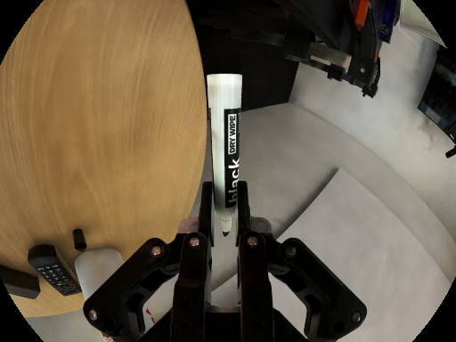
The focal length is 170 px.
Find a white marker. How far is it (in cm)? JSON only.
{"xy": [224, 118], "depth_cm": 8.4}
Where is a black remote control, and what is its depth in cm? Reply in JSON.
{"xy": [69, 285], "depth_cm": 15.2}
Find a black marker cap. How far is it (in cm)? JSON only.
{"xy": [78, 243], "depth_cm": 13.9}
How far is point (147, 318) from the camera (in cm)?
15.6
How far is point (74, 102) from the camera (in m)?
0.09
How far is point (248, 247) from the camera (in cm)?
7.3
